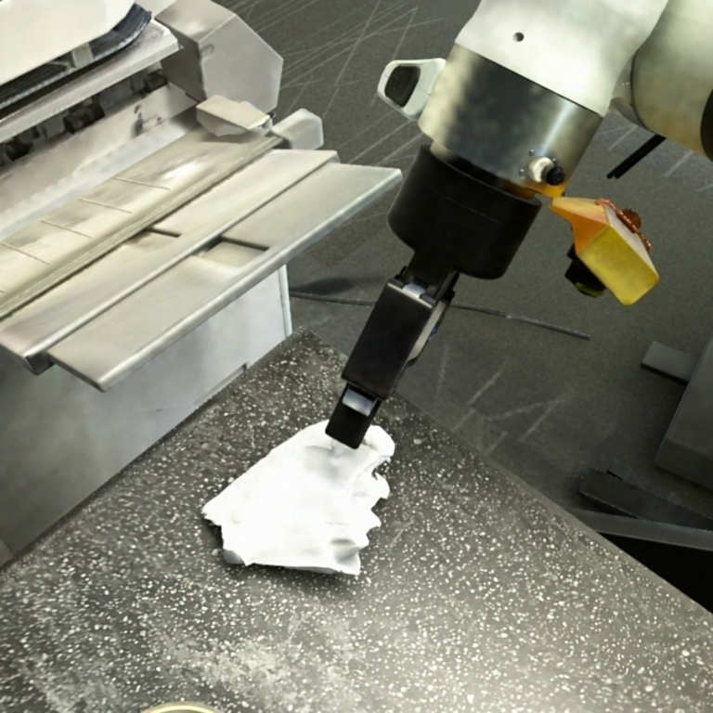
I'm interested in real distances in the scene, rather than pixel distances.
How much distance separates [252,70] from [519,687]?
0.687 metres

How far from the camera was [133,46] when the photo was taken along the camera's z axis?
781 mm

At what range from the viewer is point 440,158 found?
43.4cm

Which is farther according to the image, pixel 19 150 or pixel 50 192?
pixel 50 192

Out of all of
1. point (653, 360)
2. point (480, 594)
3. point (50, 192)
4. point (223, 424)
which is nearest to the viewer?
point (480, 594)

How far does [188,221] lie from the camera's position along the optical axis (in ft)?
2.316

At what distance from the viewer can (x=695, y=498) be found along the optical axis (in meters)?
1.509

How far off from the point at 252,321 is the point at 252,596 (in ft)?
2.327

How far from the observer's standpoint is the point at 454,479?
552 millimetres

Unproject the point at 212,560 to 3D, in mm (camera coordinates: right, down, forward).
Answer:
(-91, 128, 516)

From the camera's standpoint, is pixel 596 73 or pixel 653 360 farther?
pixel 653 360

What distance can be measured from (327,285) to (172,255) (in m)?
1.212

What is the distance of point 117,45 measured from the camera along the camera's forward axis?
76.3cm

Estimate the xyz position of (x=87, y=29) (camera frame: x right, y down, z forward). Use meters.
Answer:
(-0.239, -0.291, 0.730)

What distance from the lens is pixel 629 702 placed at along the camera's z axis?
461 millimetres

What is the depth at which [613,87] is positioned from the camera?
42.1 centimetres

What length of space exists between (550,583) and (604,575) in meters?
0.035
